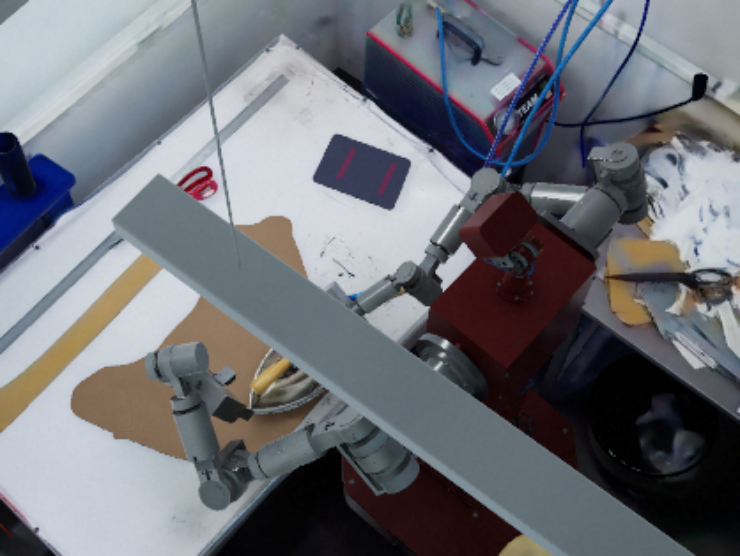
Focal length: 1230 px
How far is the black shears at (691, 280) from me, looking through this camera? A rough figure will do.

9 feet.

10 feet: is the point at (138, 395) farther than that from the camera? True or false?

False.

How far does the camera sit from the point at (22, 507)? A rough figure will do.

8 feet.

